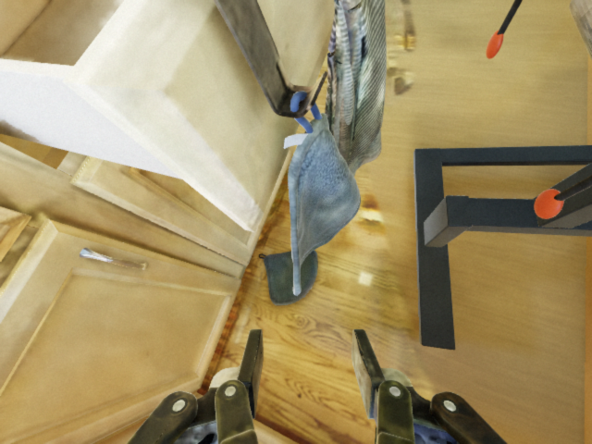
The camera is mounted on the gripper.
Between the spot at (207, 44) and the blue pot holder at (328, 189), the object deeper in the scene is the blue pot holder at (328, 189).
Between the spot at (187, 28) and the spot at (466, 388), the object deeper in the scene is the spot at (466, 388).
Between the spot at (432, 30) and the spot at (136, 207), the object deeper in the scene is the spot at (432, 30).
